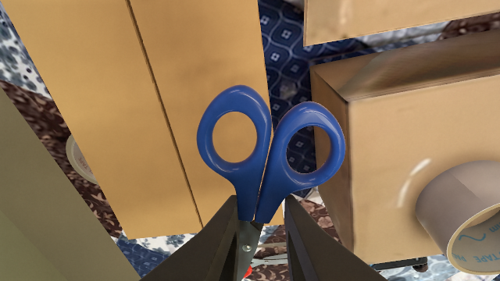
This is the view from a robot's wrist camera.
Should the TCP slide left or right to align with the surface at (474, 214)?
Hmm, right.

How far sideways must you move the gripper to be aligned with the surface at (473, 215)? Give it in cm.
It's 14.8 centimetres to the right.

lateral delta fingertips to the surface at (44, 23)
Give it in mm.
Roughly 136 millimetres to the left for the surface at (44, 23).

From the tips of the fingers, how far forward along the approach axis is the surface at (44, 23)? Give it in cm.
Close to 8.7 centimetres.

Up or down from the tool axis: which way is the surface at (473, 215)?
To aim directly at the surface at (473, 215), the end effector must shift, in its own frame, down.

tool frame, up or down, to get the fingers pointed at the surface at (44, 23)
In the end effector's frame, pointing straight at the surface at (44, 23) requires the gripper to move up.

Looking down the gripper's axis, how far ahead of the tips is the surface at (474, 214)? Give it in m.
Looks like 0.053 metres.

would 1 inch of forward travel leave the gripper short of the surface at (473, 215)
Yes.

